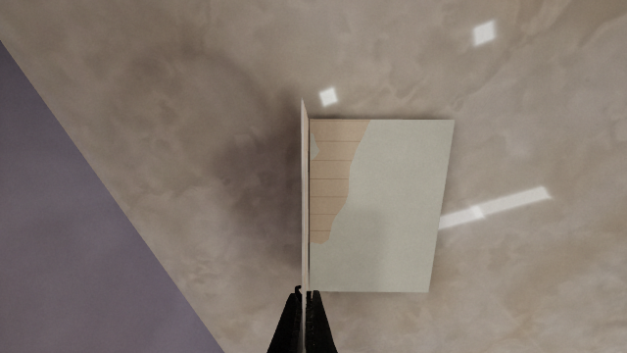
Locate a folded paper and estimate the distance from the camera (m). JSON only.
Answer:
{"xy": [376, 205], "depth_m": 0.144}

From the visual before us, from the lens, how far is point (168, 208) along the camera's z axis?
16.0cm

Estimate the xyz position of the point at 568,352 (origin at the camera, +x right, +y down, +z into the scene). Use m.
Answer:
(0.245, 0.169, 0.196)

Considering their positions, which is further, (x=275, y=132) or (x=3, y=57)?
(x=3, y=57)

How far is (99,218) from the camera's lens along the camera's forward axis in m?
0.195

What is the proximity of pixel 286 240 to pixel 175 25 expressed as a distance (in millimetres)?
160

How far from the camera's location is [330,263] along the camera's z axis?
0.154 metres

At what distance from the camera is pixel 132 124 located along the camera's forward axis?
14.0 cm

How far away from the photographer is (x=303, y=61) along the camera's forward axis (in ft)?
0.409

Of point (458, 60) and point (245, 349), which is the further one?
point (245, 349)

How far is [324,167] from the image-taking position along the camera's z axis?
0.138 m

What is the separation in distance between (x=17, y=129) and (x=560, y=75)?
38.6 cm

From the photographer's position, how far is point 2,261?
0.136 meters

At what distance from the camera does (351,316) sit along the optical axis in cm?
19.0

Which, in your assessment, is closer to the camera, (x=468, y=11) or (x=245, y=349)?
(x=468, y=11)

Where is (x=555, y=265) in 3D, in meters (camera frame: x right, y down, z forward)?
(0.196, 0.072, 0.165)

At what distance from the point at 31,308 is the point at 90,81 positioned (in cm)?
16.1

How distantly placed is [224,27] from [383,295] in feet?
0.762
